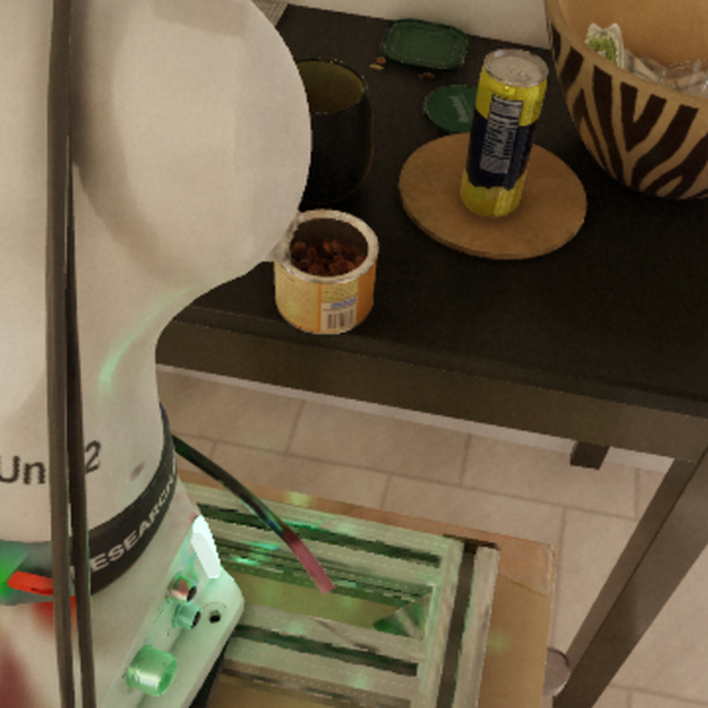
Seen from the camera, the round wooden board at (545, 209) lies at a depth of thirty-four inches.
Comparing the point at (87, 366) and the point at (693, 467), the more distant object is the point at (693, 467).
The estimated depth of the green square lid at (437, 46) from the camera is forty-two inches.
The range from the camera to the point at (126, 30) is eleven inches.
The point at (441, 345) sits thirty inches from the camera.
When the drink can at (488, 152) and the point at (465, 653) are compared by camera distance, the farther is the drink can at (488, 152).
